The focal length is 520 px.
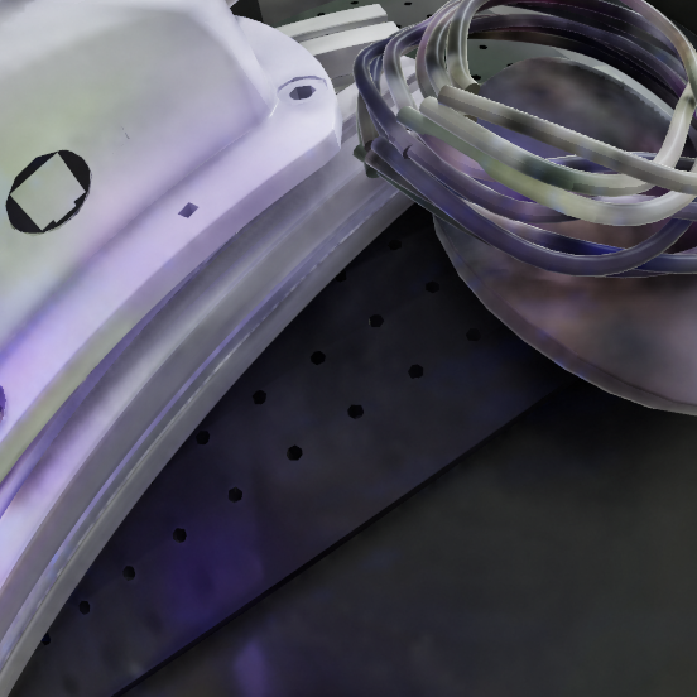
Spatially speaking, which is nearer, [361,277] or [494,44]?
[361,277]

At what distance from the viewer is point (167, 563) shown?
165 mm

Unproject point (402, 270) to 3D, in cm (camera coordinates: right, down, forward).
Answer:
(2.0, -3.0, 20.1)

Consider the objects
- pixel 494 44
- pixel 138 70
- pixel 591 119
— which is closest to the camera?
pixel 138 70

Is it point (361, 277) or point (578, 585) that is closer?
point (578, 585)

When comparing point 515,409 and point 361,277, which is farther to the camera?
point 361,277

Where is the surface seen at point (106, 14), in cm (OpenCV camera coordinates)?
(-5.7, -8.0, 9.7)

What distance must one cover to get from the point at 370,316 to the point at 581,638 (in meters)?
0.139

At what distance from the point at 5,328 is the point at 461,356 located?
5.84 inches

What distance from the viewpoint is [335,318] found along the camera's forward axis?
7.71 inches

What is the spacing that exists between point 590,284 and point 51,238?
0.149 metres

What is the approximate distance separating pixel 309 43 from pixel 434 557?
0.729 ft

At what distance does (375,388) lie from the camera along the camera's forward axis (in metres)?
0.181

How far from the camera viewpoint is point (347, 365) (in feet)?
0.612

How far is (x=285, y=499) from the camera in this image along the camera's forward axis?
168mm

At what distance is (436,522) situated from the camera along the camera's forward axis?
6.65 inches

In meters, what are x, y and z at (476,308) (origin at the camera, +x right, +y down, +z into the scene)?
(0.047, -0.016, 0.190)

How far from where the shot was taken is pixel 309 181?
0.169 meters

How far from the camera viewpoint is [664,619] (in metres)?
0.140

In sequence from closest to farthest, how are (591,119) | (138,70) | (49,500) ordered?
(138,70), (49,500), (591,119)

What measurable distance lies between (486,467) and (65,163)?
162 millimetres

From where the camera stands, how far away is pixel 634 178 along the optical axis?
0.107 meters
